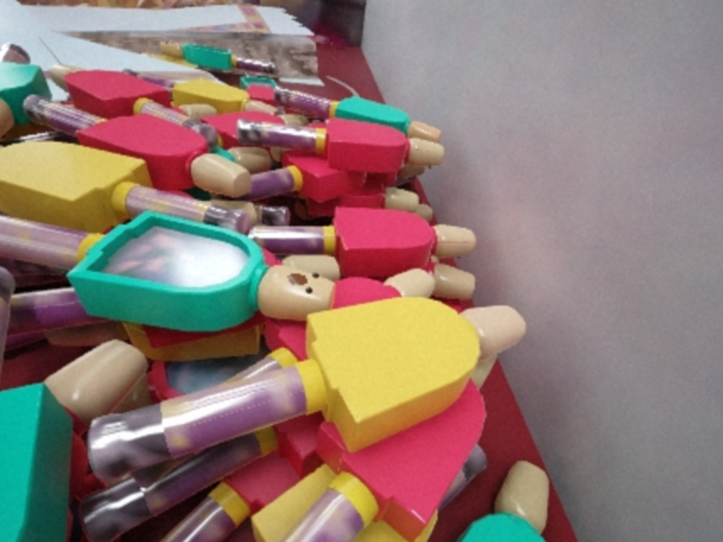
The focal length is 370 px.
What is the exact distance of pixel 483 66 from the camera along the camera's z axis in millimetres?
349

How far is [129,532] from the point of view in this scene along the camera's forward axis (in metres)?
0.187

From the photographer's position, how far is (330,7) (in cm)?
113.2

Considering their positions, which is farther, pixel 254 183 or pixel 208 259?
pixel 254 183

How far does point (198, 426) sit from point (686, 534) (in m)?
0.199

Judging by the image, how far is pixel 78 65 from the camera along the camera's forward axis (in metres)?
0.615

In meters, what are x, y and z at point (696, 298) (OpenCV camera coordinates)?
(0.138, 0.012, 0.139)

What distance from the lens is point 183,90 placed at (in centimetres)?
45.6

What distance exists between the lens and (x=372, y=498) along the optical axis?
13.9 cm

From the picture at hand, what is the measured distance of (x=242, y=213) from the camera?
233 mm

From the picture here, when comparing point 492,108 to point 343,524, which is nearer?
point 343,524

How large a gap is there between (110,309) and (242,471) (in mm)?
100

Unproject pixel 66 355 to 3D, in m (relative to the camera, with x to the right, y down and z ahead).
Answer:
(-0.192, 0.058, 0.264)

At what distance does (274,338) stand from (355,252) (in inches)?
3.38

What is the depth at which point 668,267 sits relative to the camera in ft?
0.500

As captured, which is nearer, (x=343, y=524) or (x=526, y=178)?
(x=343, y=524)

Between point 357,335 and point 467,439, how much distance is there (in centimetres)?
6.8
